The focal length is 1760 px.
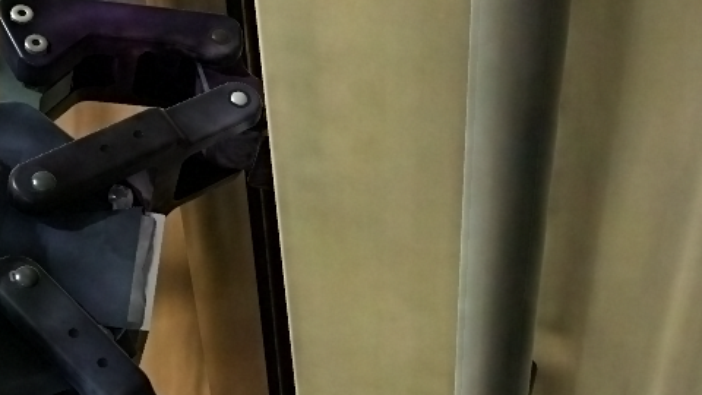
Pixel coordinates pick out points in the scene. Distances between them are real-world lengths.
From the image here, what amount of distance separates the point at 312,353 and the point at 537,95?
13.7cm

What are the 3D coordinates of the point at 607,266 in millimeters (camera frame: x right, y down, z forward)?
(43, 12, 295)

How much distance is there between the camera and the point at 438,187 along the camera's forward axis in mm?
290

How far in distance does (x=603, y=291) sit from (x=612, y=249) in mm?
13

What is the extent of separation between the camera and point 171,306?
2.245 meters

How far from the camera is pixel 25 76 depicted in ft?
1.372

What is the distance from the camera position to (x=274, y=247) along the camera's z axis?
5.045 feet

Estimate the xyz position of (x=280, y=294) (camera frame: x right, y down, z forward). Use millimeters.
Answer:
(-64, 88, 1597)

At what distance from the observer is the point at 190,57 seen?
0.432m

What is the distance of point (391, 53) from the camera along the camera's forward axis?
0.266 meters

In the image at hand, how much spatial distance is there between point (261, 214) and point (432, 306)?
46.72 inches

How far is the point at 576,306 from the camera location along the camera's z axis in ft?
1.006

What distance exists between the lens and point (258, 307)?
1608 mm

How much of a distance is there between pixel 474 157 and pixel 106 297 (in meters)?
0.173

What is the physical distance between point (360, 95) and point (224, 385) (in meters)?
1.465

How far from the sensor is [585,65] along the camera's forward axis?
0.842 ft

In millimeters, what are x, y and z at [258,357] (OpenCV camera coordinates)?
(-88, 153, 1677)
